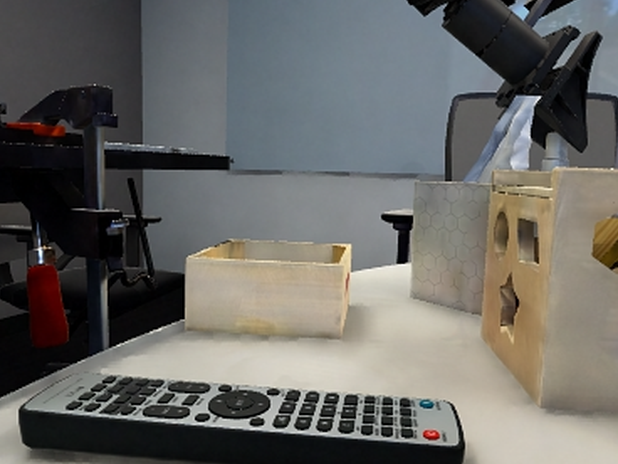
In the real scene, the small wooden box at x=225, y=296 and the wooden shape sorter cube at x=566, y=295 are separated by 0.260 m, point to point.
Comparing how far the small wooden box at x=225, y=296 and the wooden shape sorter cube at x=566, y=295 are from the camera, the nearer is the wooden shape sorter cube.
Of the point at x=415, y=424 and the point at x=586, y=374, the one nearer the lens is the point at x=415, y=424.
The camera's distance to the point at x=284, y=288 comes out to 0.423 m.
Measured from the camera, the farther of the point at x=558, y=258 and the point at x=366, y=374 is the point at x=366, y=374.
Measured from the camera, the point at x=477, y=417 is 0.286 m away.
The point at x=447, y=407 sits 0.250 m from the camera.
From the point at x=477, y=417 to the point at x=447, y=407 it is 0.049 m.
